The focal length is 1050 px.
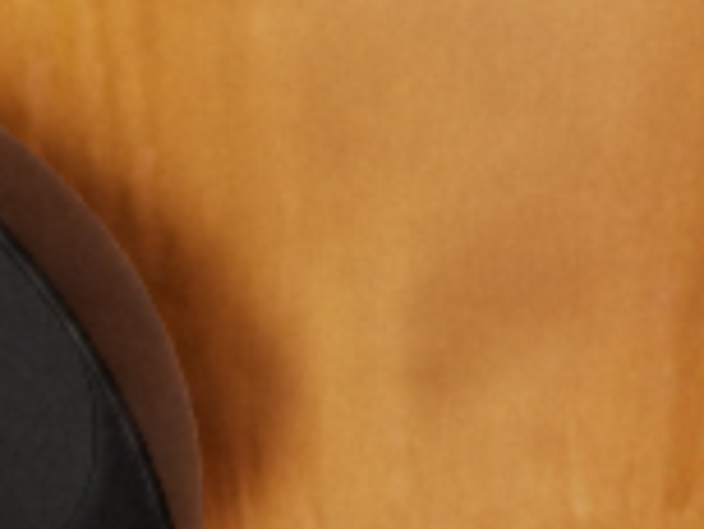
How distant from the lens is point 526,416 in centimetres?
18.9

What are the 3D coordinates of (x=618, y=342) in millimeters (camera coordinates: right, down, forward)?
(44, 14, 182)

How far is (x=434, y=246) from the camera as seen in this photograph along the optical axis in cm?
18.3

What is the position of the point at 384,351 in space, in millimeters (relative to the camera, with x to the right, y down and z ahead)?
(5, 16, 190)

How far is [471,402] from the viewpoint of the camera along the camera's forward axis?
19.0 cm

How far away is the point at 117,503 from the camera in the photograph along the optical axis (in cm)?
20.5

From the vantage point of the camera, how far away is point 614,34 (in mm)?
169

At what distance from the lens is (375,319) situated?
18.9 centimetres

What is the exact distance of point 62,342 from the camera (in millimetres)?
199

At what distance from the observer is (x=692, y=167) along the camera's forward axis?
17.2 cm

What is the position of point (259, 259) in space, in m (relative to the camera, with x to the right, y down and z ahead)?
(-0.017, 0.000, 0.190)

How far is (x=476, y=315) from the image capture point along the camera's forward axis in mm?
185
